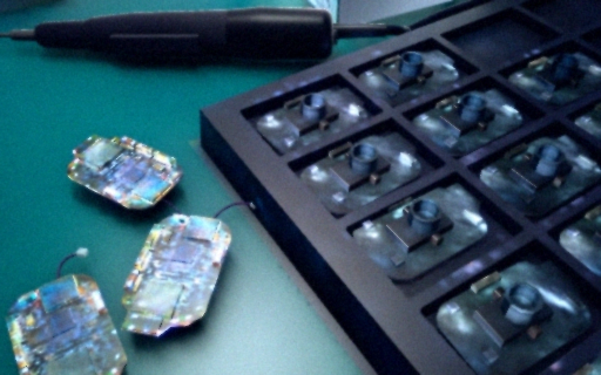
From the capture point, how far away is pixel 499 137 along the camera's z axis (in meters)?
0.32

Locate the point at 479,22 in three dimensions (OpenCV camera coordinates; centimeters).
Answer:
(12.4, -11.5, 39.2)

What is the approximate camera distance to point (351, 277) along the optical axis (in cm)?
24.0

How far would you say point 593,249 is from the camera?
0.841ft

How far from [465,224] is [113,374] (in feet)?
0.55

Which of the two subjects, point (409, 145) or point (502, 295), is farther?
point (409, 145)

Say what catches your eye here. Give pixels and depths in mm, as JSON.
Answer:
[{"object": "black tray", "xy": [534, 31], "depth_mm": 393}, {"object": "black electric screwdriver", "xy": [152, 31], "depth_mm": 385}]

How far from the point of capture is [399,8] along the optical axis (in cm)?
43.6

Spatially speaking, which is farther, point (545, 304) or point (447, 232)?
point (447, 232)

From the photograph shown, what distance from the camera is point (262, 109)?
329mm

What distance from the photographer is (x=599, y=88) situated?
34.7cm

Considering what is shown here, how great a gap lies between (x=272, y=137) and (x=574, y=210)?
15.6 cm

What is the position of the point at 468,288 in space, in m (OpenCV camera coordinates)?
(0.073, 0.044, 0.244)

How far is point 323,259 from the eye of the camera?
0.814ft

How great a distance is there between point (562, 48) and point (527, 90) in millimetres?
59

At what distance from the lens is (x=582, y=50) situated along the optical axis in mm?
368

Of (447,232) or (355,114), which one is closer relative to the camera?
(447,232)

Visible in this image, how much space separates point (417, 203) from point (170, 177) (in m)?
0.13
